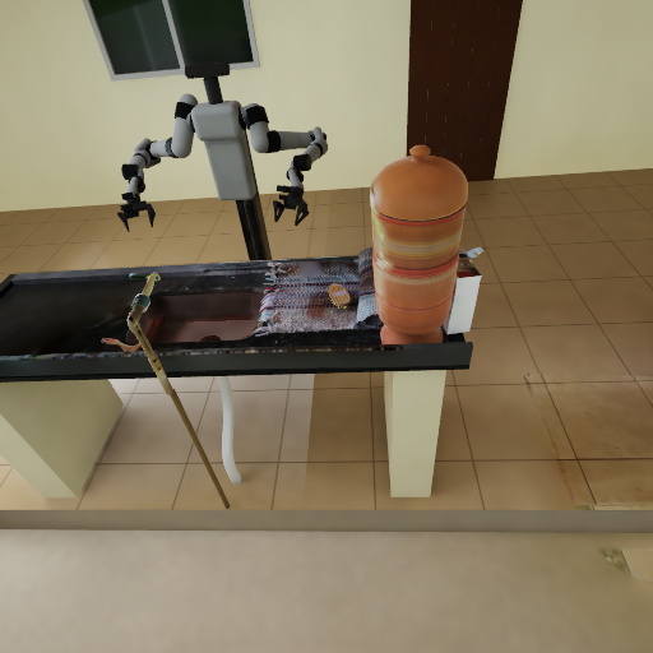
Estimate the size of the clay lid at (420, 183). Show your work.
True size ≈ 22.0 cm
Edge pixels: (372, 183), (468, 183)
Apparent size = 468 - 372 = 96 px
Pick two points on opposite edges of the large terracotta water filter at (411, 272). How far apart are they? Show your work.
True size ≈ 21.5 cm
Edge pixels: (373, 272), (456, 273)
Apparent size = √((456 - 373)² + (273 - 272)²) = 83 px
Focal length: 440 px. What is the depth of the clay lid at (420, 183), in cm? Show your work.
Depth = focal length · true size / apparent size = 440 · 22.0 / 96 = 100.8 cm
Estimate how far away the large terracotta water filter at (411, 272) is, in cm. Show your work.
Depth = focal length · true size / apparent size = 440 · 21.5 / 83 = 114.0 cm
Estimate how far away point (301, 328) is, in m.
1.47
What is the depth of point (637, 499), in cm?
174.8
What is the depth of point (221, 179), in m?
1.99
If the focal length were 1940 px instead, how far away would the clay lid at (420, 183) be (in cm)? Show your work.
Depth = focal length · true size / apparent size = 1940 · 22.0 / 96 = 444.6 cm
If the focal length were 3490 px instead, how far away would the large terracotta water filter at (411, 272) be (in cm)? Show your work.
Depth = focal length · true size / apparent size = 3490 · 21.5 / 83 = 904.0 cm
